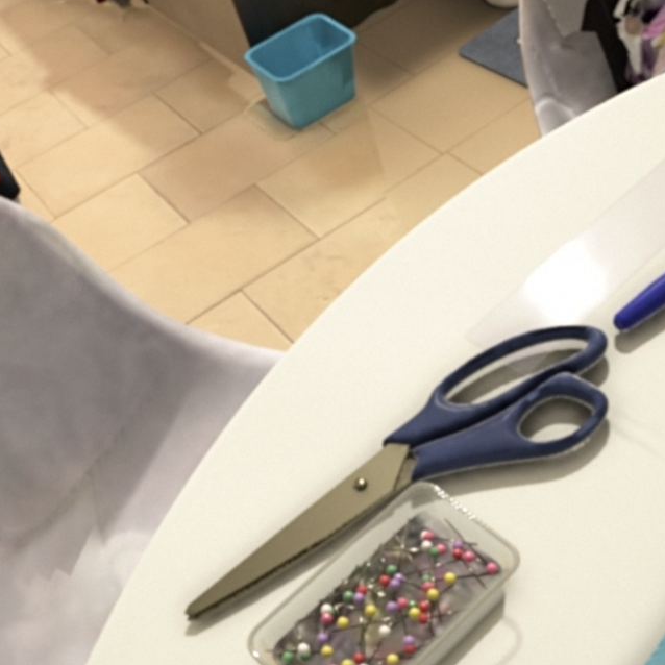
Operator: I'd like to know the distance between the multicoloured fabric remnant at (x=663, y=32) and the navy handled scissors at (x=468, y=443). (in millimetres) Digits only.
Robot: 725
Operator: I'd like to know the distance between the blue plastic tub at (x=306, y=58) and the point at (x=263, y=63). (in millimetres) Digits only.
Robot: 99
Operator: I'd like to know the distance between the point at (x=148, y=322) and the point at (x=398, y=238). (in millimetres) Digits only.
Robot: 873
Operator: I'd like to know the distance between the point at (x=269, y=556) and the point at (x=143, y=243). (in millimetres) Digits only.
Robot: 1466
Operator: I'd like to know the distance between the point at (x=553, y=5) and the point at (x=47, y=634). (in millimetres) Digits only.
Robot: 742
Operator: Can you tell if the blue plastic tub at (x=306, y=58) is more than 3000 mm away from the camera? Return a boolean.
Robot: False
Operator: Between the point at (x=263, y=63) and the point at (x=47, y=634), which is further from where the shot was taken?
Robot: point at (x=263, y=63)
